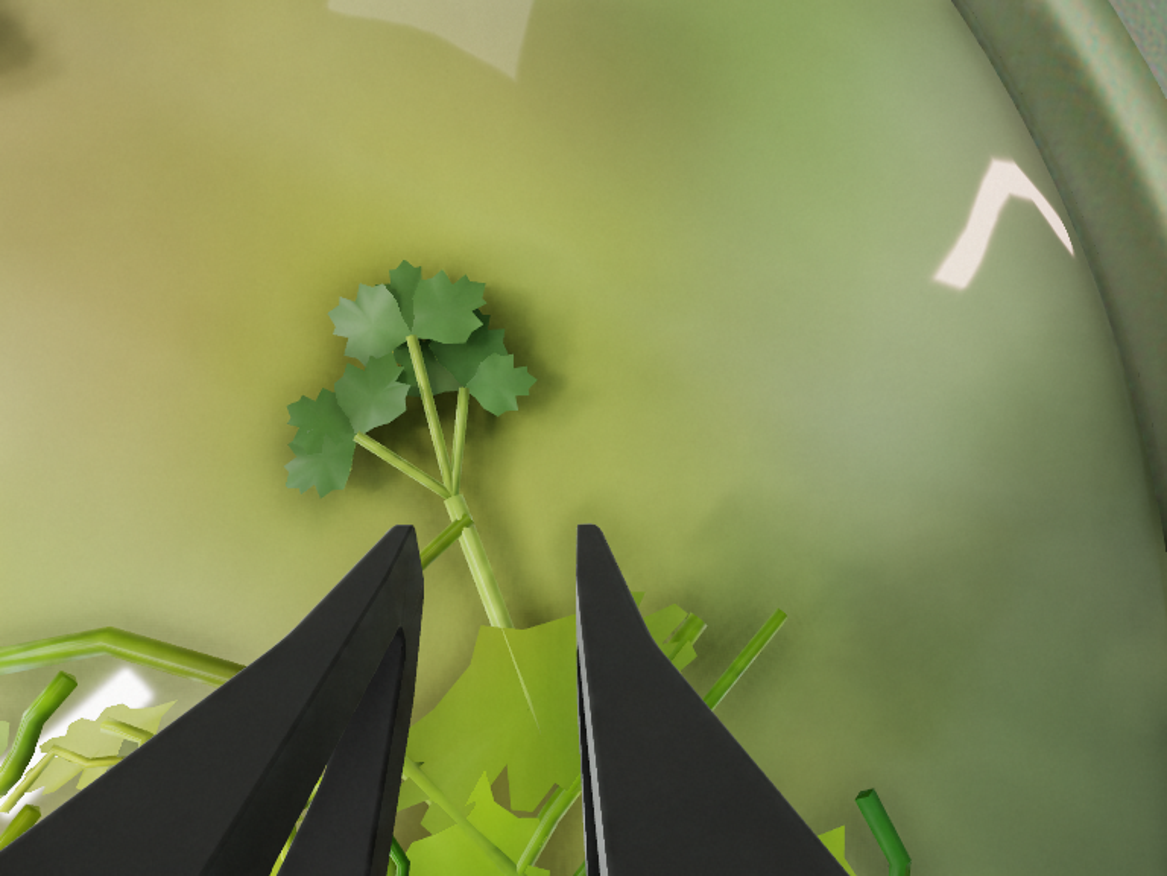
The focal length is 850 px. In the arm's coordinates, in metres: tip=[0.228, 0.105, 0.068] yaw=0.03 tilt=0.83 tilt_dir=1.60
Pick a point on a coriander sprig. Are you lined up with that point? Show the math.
Coriander sprig: pixel (373, 318)
Where the gripper would land if lowered straight down: (516, 558)
Error right in the picture ≈ -0.027 m
Error up in the picture ≈ 0.045 m
Picture right, in the arm's axes = (cos(yaw), sin(yaw)) = (cos(0.03), sin(0.03)) = (1.000, 0.030)
Picture up, in the arm's axes = (-sin(yaw), cos(yaw)) = (-0.030, 1.000)
Move = error right × picture right + error up × picture up = -0.027 × (1.000, 0.030) + 0.045 × (-0.030, 1.000) = (-0.028, 0.044) m
Target = tip + move = (0.228, 0.105) + (-0.028, 0.044) = (0.200, 0.149) m
Length of the move = √((-0.028)² + 0.044²) = 0.052 m
Lined up (within 0.02 m)? 0.052 ≥ 0.02, so no
